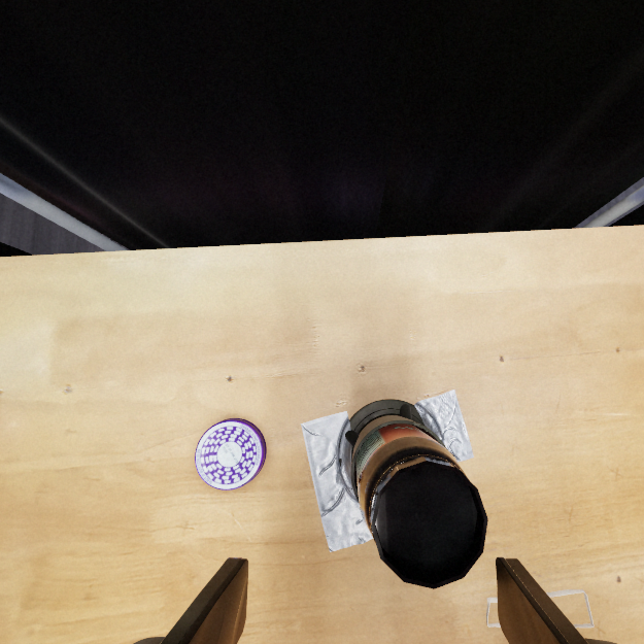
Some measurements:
1. Please give the horizontal and the vertical move that line up the jaws with the black round holder at (372, 415).
right: 7 millimetres and up: 37 millimetres
2. Please give the horizontal and the vertical move that line up the jaws with pixel (134, 359).
left: 240 millimetres and up: 95 millimetres
3. Please give the horizontal and the vertical move that line up the jaws with pixel (27, 413).
left: 336 millimetres and up: 40 millimetres
